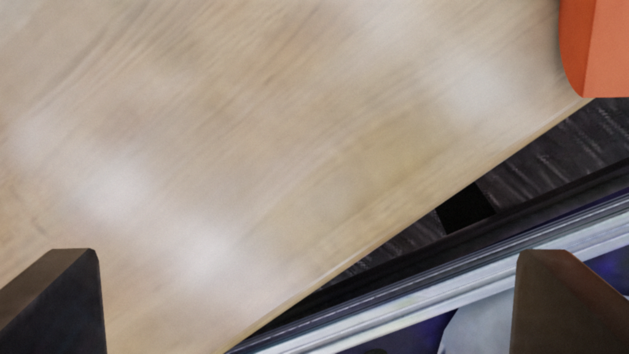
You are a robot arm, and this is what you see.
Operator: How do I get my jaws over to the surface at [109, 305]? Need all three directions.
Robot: Left 12.0 cm, down 11.3 cm, forward 23.5 cm.
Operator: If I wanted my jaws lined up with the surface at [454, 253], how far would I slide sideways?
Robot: Right 11.0 cm.
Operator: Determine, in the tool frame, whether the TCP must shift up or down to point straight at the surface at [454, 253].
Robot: Down.
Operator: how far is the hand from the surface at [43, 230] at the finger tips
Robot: 28.3 cm.
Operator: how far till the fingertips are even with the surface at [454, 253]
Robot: 35.3 cm.
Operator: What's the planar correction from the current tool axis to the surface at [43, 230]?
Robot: Left 15.1 cm, down 6.6 cm.
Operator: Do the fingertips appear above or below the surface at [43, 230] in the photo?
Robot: Below.
